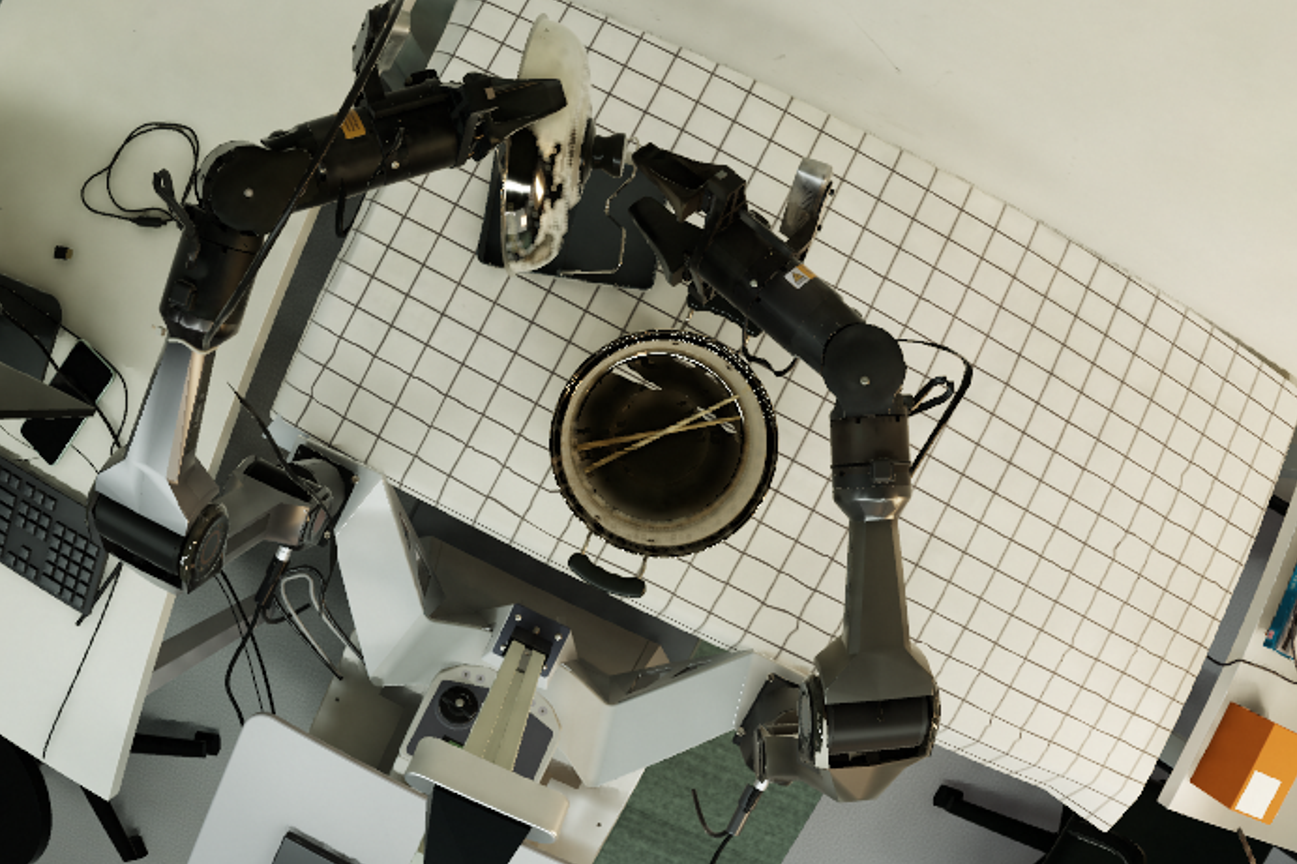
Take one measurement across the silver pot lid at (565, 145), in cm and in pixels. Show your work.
Real span ~ 17.4 cm
Edges: (551, 260), (579, 39)
Apparent span = sqrt((579 - 551)**2 + (260 - 39)**2) = 223 px
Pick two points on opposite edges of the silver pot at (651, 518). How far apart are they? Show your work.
Real span ~ 22.7 cm
Edges: (568, 507), (758, 379)
Apparent span = sqrt((758 - 568)**2 + (507 - 379)**2) = 229 px
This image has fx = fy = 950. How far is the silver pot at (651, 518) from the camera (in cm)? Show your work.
Distance = focal length * real span / apparent span = 950 * 22.7 / 229 = 94.2 cm
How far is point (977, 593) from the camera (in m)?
1.032
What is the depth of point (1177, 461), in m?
1.028
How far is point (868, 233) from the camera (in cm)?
104.7
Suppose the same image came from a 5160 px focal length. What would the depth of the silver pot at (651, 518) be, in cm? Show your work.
Distance = focal length * real span / apparent span = 5160 * 22.7 / 229 = 511.5 cm
